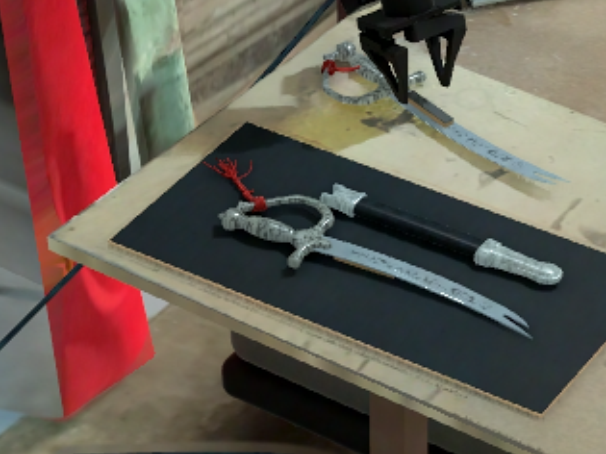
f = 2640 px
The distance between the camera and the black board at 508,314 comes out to 266 cm.
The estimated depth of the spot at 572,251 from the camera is 274 cm.
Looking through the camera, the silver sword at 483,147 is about 288 cm away.
